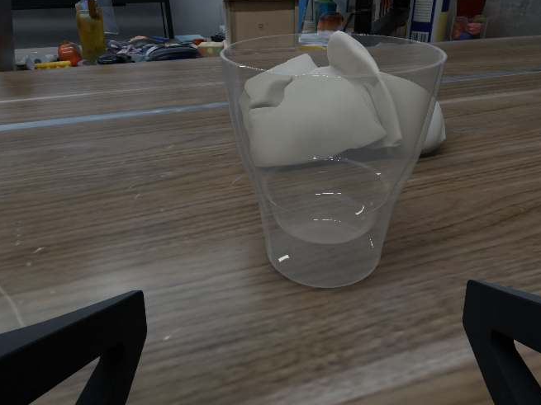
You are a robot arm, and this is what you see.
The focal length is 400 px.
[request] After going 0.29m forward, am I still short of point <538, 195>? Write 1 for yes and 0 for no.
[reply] 0
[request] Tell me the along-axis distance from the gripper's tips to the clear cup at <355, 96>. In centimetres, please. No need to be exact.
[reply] 4cm
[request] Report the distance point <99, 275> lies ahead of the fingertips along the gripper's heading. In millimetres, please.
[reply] 83mm
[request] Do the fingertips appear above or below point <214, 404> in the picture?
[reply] above
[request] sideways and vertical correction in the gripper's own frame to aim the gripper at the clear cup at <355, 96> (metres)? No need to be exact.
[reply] 0.02m to the right; 0.05m up
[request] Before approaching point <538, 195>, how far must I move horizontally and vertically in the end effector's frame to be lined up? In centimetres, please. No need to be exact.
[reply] 16cm to the right; 2cm down
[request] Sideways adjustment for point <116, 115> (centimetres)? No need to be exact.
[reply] 18cm to the left
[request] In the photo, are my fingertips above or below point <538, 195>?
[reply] below
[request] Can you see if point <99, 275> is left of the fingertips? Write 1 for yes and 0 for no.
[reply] 1
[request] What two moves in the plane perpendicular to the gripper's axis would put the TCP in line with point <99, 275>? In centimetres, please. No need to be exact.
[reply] 10cm to the left; 4cm down
